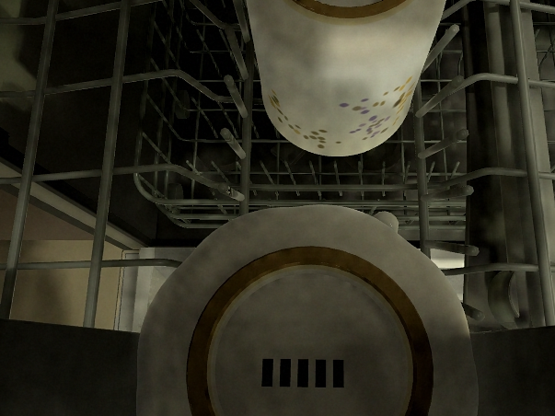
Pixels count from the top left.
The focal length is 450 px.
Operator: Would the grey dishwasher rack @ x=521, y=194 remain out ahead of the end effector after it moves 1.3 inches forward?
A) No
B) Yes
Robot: B
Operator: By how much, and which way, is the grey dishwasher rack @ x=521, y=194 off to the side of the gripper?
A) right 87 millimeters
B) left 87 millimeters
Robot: A
